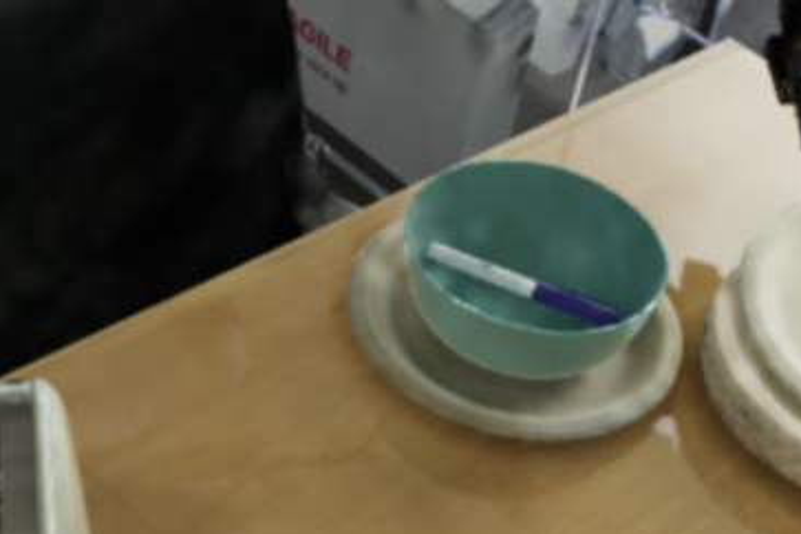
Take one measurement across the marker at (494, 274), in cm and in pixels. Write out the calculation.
Real size ≈ 7.5 cm
Edges: (428, 248), (533, 290)
Size in the image = √((533 - 428)² + (290 - 248)²) = 113 px
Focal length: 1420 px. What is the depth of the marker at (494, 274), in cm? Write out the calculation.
Depth = focal length × real size / size in the image = 1420 × 7.5 / 113 = 94.2 cm
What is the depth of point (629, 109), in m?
1.156
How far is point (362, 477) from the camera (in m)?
0.837
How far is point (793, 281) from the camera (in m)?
0.969
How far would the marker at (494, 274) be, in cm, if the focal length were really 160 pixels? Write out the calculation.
Depth = focal length × real size / size in the image = 160 × 7.5 / 113 = 10.6 cm
